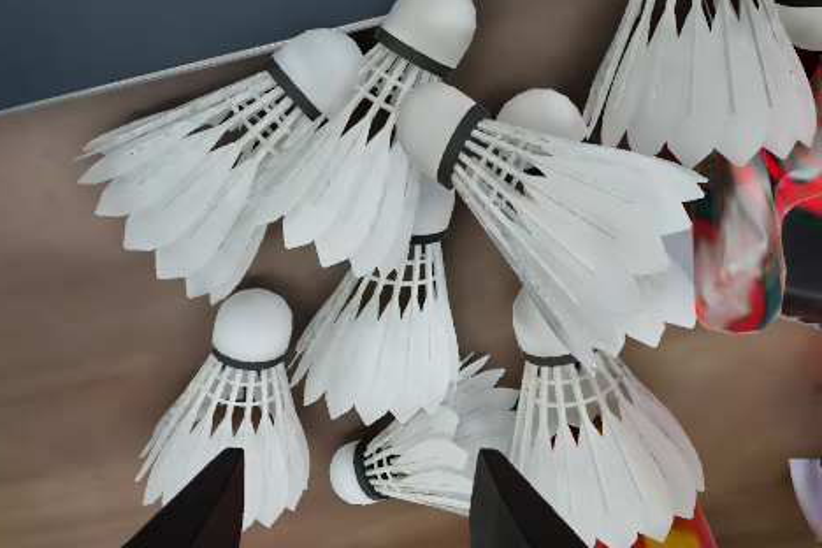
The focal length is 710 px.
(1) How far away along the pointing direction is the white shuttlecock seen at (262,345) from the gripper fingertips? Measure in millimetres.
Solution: 110 mm.
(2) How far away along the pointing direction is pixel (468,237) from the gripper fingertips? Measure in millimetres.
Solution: 132 mm.
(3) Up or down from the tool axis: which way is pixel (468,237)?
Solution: Down.
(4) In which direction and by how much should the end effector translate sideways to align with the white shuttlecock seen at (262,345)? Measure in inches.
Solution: 1.4 in to the left.
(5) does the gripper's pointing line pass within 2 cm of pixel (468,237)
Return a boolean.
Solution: False
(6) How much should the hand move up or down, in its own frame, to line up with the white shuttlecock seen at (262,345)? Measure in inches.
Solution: 1.9 in down.
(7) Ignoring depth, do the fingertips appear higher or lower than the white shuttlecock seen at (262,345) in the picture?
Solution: Lower.
